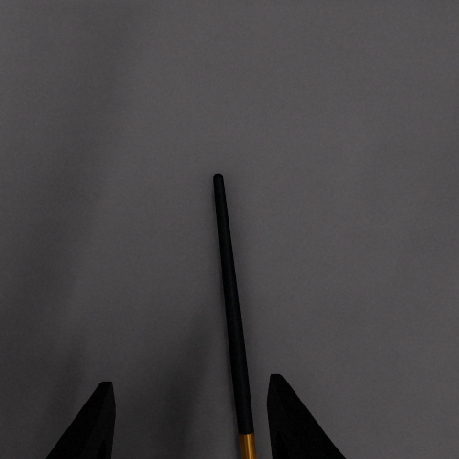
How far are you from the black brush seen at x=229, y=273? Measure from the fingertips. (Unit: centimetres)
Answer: 5.7 cm
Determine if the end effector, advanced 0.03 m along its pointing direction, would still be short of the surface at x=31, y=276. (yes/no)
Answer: Yes
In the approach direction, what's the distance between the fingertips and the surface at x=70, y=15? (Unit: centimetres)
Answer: 10.9 cm
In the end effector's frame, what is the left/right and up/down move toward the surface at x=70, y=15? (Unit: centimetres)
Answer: Left by 5.0 cm, up by 9.4 cm
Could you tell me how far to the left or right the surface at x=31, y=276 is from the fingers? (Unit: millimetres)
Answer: Left by 68 mm
